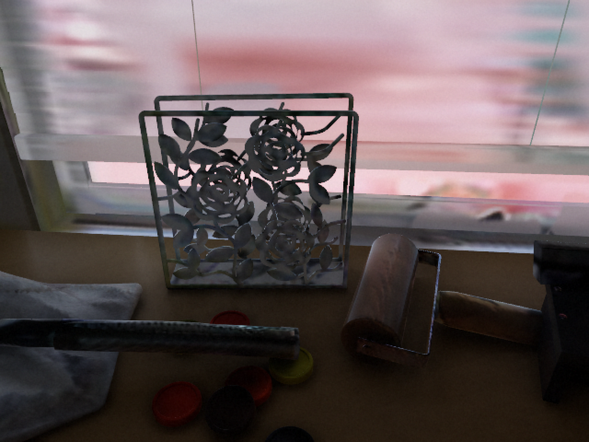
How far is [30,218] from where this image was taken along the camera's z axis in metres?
0.527

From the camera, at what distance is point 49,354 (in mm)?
326

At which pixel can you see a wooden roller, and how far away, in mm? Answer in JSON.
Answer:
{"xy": [374, 319], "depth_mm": 319}

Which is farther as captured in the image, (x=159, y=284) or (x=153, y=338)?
(x=159, y=284)

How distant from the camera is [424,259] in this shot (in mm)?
415

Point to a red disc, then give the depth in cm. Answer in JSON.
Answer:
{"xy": [169, 411], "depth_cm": 29.9}

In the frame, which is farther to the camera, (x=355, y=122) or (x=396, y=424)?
(x=355, y=122)

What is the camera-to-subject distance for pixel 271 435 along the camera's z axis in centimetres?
28.3

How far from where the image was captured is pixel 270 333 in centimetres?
32.7

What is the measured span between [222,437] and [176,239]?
15.8 centimetres

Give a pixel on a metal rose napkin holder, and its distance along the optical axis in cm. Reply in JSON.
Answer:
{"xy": [287, 273], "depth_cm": 40.0}

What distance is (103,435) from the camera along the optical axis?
0.290 metres

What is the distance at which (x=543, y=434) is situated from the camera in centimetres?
29.0

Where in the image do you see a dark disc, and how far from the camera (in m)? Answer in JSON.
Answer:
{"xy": [220, 412], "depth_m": 0.295}

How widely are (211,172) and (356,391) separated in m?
0.204

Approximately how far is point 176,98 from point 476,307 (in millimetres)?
271

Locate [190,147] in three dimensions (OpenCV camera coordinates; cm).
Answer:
(-7.4, -5.2, 34.4)

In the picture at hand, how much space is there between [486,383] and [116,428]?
0.790 ft

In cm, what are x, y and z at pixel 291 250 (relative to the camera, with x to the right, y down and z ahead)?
(-0.3, 2.3, 38.8)

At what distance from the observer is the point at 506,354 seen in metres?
0.346
